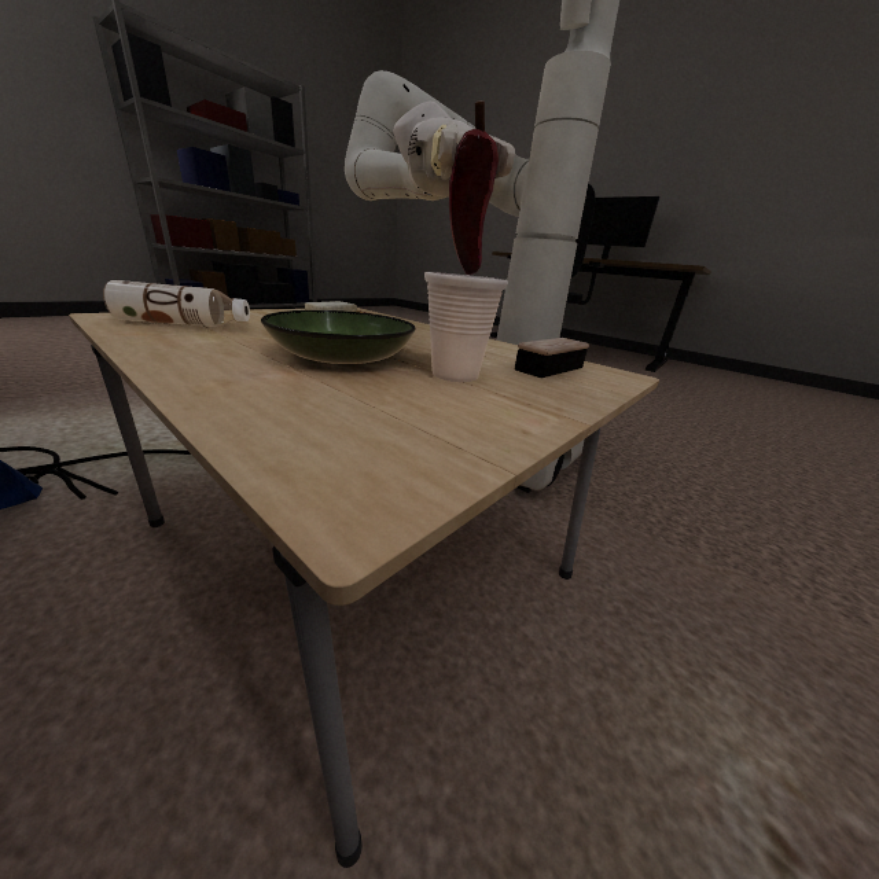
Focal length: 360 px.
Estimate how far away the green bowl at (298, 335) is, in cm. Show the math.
Real size: about 17.1 cm
Edges: (271, 337), (410, 337)
Apparent size = 410 - 271 = 139 px
Distance = focal length * real size / apparent size = 360 * 17.1 / 139 = 44.3 cm
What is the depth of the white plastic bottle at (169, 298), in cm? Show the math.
Real size: about 6.0 cm
Edges: (168, 322), (171, 285)
Apparent size = sqrt((171 - 168)^2 + (322 - 285)^2) = 37 px
Distance = focal length * real size / apparent size = 360 * 6.0 / 37 = 58.4 cm
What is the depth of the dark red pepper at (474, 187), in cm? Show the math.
Real size: about 4.7 cm
Edges: (449, 183), (492, 190)
Apparent size = sqrt((492 - 449)^2 + (190 - 183)^2) = 44 px
Distance = focal length * real size / apparent size = 360 * 4.7 / 44 = 38.5 cm
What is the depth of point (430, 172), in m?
0.452
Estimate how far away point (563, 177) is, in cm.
78.3
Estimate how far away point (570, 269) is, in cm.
89.1
